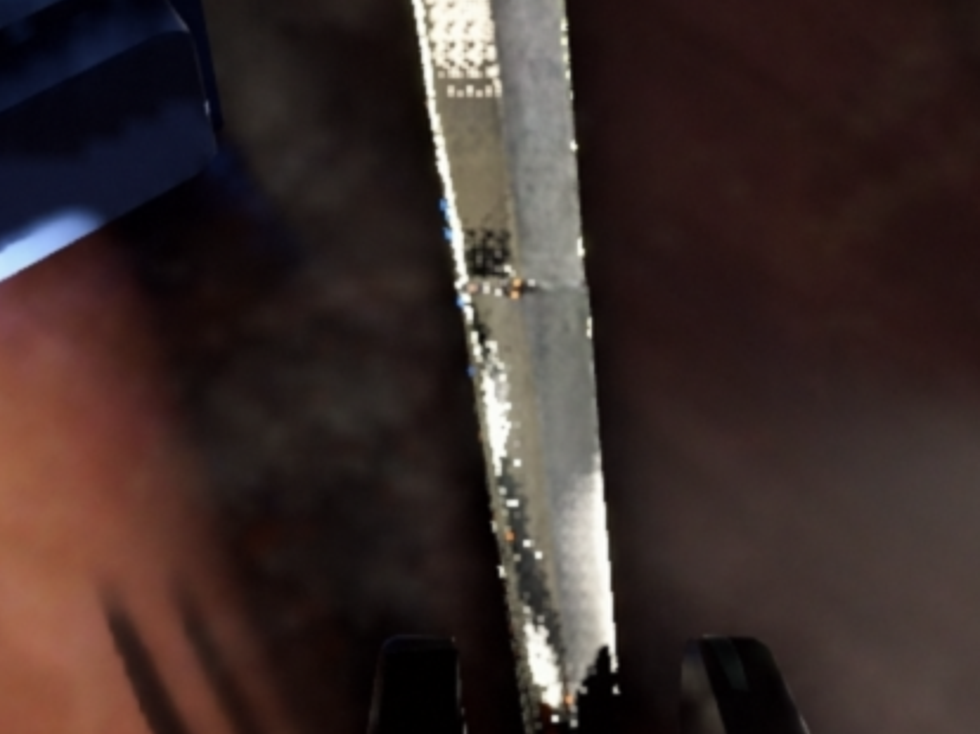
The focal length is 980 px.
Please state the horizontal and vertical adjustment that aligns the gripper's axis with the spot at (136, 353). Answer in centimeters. 4.2 cm left / 2.7 cm up.
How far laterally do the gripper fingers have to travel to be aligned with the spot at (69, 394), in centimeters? 4.8 cm left.
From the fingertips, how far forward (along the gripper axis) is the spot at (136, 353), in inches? 0.8 in.
